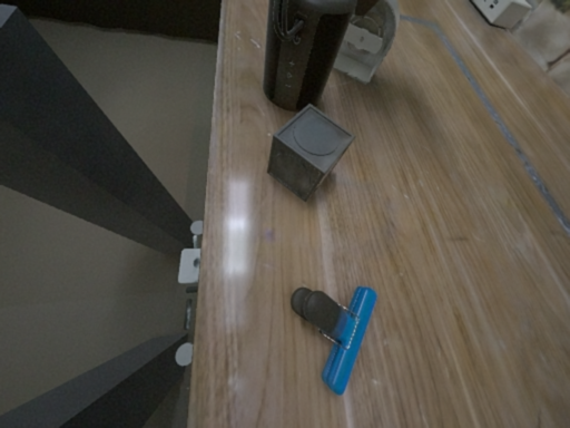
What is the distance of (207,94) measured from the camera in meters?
1.381

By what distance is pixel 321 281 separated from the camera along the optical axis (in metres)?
0.169

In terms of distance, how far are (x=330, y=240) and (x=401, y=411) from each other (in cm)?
14.0

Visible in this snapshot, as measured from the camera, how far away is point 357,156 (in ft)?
0.768

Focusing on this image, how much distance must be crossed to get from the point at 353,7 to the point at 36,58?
39.6 centimetres

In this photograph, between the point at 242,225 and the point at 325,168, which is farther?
the point at 242,225

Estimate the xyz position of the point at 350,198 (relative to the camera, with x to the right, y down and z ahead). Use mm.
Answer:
(73, -17, 208)

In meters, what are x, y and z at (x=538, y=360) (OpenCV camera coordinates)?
(0.242, 0.140, 0.179)

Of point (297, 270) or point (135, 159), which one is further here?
point (135, 159)

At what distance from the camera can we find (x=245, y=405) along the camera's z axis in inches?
5.07

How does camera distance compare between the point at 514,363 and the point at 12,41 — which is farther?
the point at 12,41

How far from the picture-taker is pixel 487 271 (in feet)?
0.675

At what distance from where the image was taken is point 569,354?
0.612 ft

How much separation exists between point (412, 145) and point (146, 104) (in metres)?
1.615

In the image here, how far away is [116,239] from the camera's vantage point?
0.924 m

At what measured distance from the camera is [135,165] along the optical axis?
1.514ft

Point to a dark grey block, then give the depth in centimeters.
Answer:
(292,163), 16.3 centimeters

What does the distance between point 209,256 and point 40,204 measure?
53.97 inches
